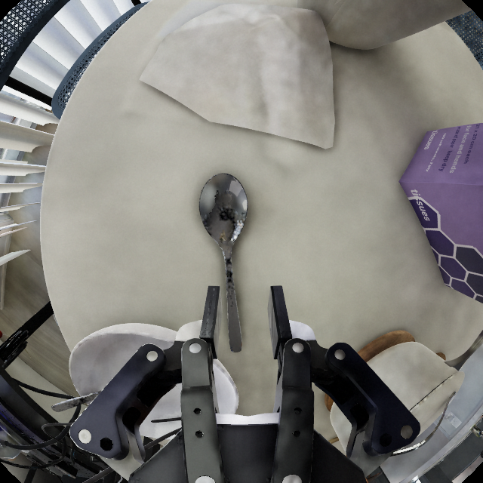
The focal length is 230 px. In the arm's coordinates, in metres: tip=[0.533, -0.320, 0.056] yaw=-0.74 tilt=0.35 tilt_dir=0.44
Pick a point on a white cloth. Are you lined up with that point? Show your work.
White cloth: at (220, 56)
Going straight down, the gripper lands at: (232, 260)
Error right in the image ≈ -0.012 m
Error up in the image ≈ 0.185 m
Image right, in the arm's axes = (cos(yaw), sin(yaw)) = (cos(-0.74), sin(-0.74)) = (0.738, -0.674)
Image up, in the arm's axes = (-sin(yaw), cos(yaw)) = (0.674, 0.738)
Move = error right · image right + error up · image up = -0.012 · (0.738, -0.674) + 0.185 · (0.674, 0.738) = (0.116, 0.145) m
New position = tip + move = (0.533, -0.320) + (0.116, 0.145) = (0.649, -0.175) m
Distance to move = √(0.116² + 0.145²) = 0.186 m
Lined up (within 0.02 m)? 0.186 ≥ 0.02, so no
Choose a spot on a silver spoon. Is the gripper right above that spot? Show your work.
Silver spoon: at (217, 215)
Going straight down, the gripper lands at: (232, 260)
Error right in the image ≈ -0.013 m
Error up in the image ≈ 0.042 m
Image right, in the arm's axes = (cos(yaw), sin(yaw)) = (cos(-0.74), sin(-0.74)) = (0.738, -0.674)
Image up, in the arm's axes = (-sin(yaw), cos(yaw)) = (0.674, 0.738)
Move = error right · image right + error up · image up = -0.013 · (0.738, -0.674) + 0.042 · (0.674, 0.738) = (0.019, 0.040) m
New position = tip + move = (0.533, -0.320) + (0.019, 0.040) = (0.552, -0.280) m
Distance to move = √(0.019² + 0.040²) = 0.044 m
Lined up (within 0.02 m)? 0.044 ≥ 0.02, so no
